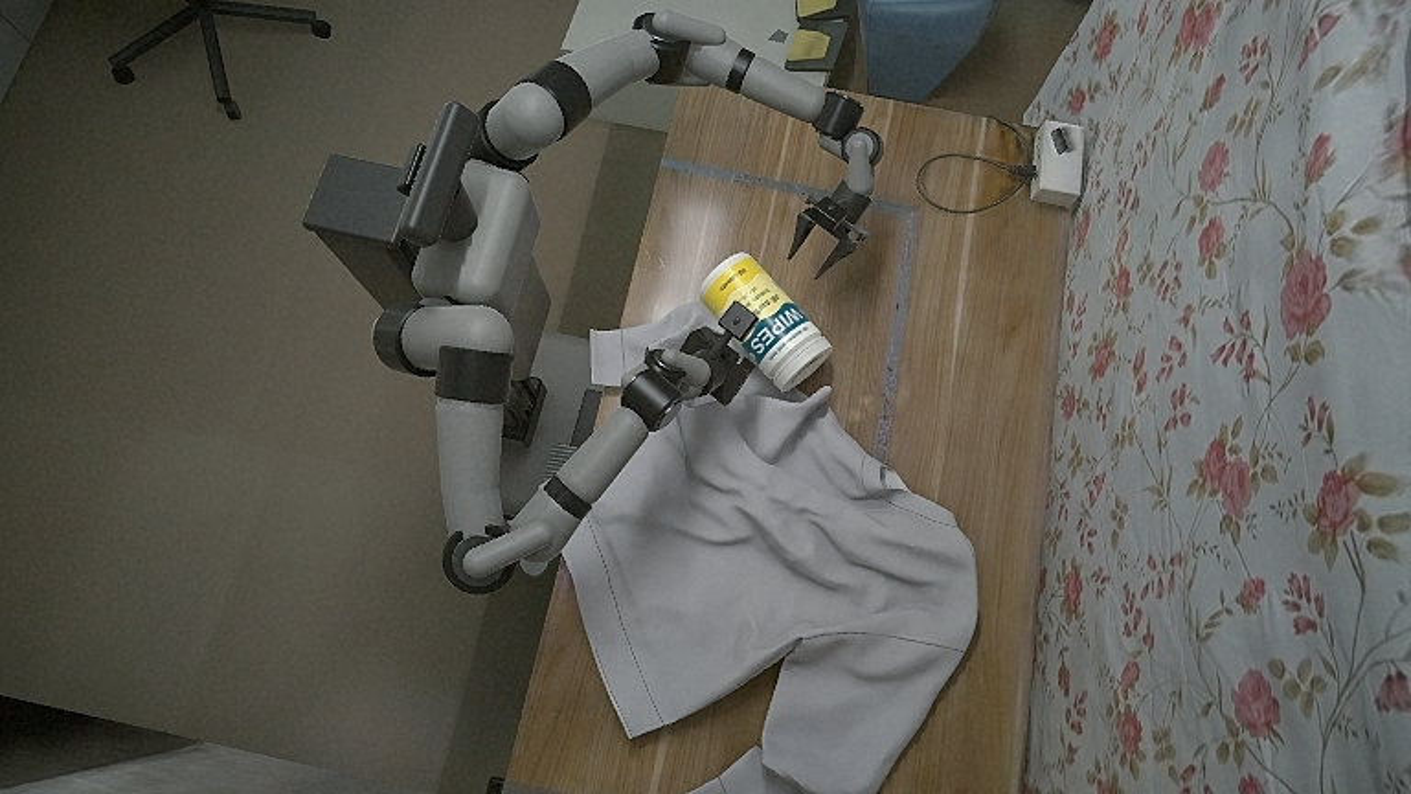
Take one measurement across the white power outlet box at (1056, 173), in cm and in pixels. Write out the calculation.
Real span ~ 14.7 cm
Endpoints: (1054, 205), (1061, 123)
Apparent span = sqrt((1061 - 1054)**2 + (205 - 123)**2) = 82 px
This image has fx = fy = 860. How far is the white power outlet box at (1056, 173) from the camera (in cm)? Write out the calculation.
Distance = focal length * real span / apparent span = 860 * 14.7 / 82 = 154.2 cm
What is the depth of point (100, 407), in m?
2.280
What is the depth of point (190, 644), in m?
2.107
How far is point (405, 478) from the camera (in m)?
2.233
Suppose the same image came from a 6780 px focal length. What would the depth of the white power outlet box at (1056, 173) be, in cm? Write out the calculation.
Distance = focal length * real span / apparent span = 6780 * 14.7 / 82 = 1215.4 cm
